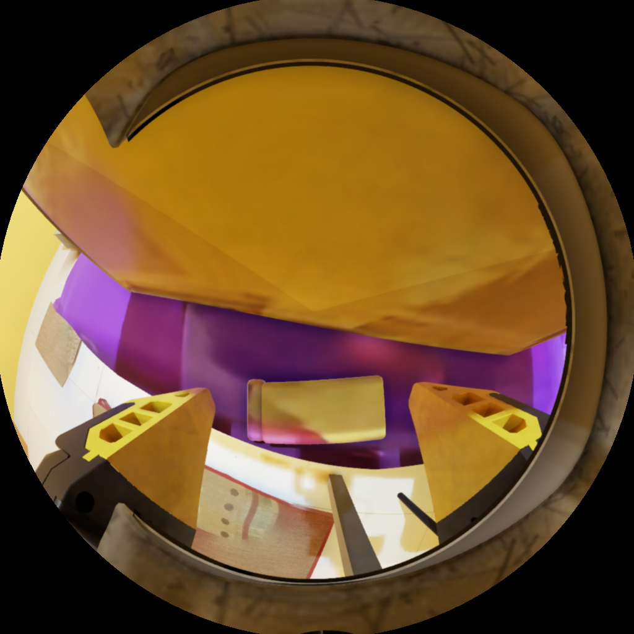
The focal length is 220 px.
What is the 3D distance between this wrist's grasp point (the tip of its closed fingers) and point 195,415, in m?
0.050

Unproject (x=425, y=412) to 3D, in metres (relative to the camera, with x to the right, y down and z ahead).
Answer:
(0.045, 0.040, 0.079)

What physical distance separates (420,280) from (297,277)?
0.146 feet

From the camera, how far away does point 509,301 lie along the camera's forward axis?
6.4 cm

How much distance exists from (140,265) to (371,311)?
0.412ft

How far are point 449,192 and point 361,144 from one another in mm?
21

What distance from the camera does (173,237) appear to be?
0.223 feet

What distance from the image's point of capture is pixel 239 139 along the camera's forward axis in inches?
1.29

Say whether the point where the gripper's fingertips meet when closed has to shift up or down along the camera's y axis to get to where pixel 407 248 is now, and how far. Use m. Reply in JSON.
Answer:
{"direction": "up", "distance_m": 0.055}

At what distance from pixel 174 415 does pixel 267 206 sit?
0.073 meters

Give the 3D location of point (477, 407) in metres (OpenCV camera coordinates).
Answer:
(0.054, 0.031, 0.057)

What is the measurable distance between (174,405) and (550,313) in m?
0.163

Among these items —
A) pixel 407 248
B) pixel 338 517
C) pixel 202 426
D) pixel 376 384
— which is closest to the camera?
pixel 407 248

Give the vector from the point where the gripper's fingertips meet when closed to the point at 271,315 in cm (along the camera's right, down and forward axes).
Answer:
(-2.4, -3.7, 3.7)

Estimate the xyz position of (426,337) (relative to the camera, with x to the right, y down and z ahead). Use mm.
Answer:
(62, 12, 116)

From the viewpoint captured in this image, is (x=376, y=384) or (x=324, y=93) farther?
(x=376, y=384)

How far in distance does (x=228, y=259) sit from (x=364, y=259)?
50 mm

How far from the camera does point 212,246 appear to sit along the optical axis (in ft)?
0.234

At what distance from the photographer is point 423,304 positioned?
8.2cm

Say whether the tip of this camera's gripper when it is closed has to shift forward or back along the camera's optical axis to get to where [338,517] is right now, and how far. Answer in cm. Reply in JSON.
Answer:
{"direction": "forward", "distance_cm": 22.5}

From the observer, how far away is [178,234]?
66 millimetres

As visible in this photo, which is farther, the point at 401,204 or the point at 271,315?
the point at 271,315

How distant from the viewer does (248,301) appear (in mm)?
115

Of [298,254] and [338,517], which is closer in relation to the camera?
[298,254]

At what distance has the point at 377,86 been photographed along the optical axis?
2.0 centimetres

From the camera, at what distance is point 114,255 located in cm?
8.5

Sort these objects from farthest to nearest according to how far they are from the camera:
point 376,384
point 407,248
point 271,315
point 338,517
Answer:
point 338,517 → point 271,315 → point 376,384 → point 407,248
